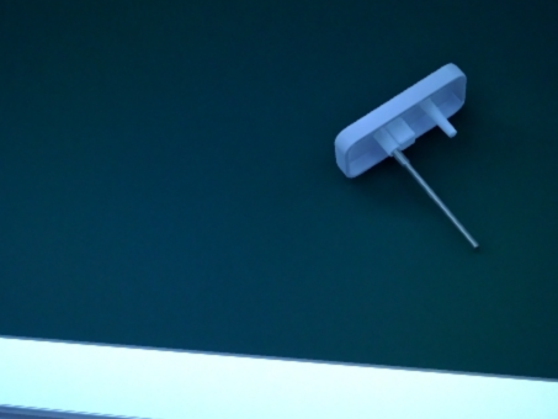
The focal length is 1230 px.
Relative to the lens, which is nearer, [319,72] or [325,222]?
[325,222]

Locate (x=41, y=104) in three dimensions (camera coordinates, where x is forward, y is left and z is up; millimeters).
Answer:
(399, 77, 34)

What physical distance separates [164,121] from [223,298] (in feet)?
0.23

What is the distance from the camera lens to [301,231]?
0.35 meters

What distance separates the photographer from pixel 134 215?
36.3cm

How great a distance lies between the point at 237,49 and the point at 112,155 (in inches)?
2.12

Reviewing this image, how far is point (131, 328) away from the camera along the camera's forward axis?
1.111 feet

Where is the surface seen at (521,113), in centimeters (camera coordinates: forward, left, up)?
(35.5, -7.0, 2.8)

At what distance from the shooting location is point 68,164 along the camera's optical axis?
0.38 metres

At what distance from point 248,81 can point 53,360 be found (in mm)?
114

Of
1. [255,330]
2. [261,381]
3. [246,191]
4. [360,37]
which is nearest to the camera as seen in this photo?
[261,381]

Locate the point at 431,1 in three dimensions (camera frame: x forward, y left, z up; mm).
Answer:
(390, -48, 66)

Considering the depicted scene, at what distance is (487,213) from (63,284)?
0.398ft

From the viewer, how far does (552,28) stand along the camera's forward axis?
0.37 m

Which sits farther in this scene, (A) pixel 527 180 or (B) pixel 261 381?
(A) pixel 527 180

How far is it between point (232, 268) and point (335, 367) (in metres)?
0.06

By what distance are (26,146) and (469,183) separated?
141mm

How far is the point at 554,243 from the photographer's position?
0.33 m

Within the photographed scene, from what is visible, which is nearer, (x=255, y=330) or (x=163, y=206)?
(x=255, y=330)

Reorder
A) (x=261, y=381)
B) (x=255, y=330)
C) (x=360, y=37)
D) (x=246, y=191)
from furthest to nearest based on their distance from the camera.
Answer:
(x=360, y=37), (x=246, y=191), (x=255, y=330), (x=261, y=381)

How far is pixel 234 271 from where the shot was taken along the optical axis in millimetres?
343

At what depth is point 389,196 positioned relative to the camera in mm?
347

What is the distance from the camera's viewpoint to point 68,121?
0.39m
